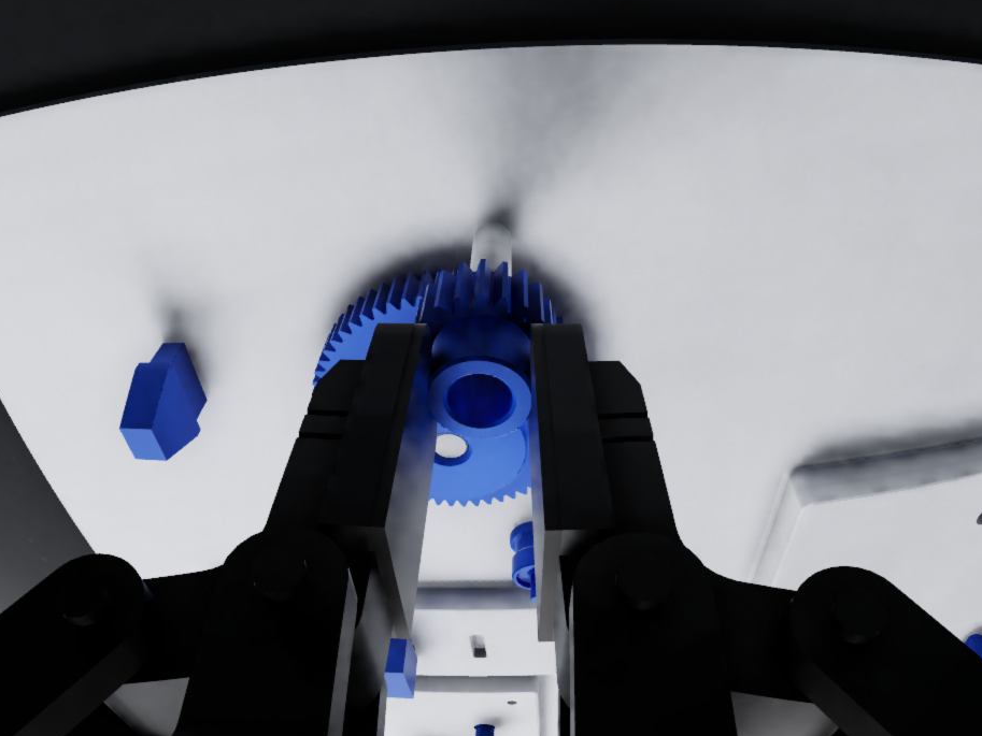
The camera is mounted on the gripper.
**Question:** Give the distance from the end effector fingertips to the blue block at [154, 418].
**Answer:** roughly 0.083 m

